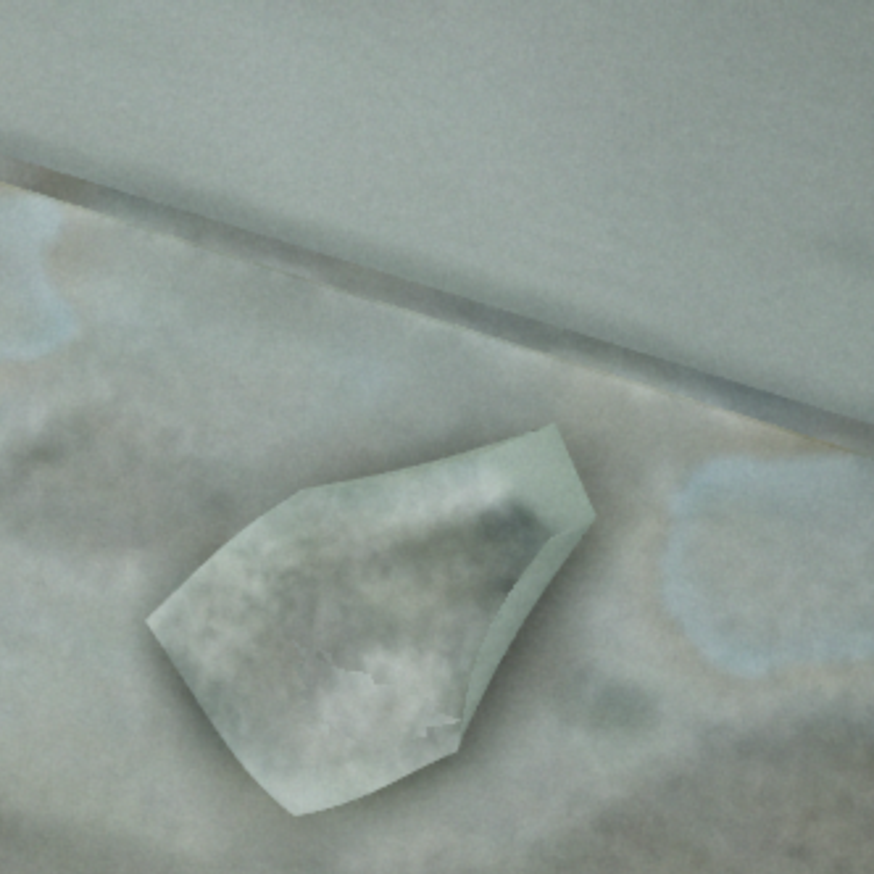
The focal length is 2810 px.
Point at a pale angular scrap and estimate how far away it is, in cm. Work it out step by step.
Location: (304, 672)
Endpoints: (214, 726), (583, 487)
Size in the image = √((583 - 214)² + (726 - 487)²) = 440 px
True size ≈ 5.0 cm
Distance = focal length · true size / size in the image = 2810 · 5.0 / 440 = 31.9 cm
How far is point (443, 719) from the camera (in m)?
0.30
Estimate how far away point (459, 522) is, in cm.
30.5
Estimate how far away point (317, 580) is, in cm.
30.1
